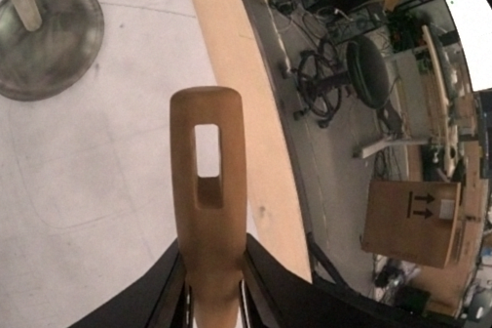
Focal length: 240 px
The gripper should point straight at the silver metal stand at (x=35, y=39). How far must it move in each in-plane direction? Roughly is fine.
left: 6 in, up: 4 in

If we only count the gripper's forward direction, how far is the silver metal stand from the fingertips? Roughly is fine.
approximately 5 in

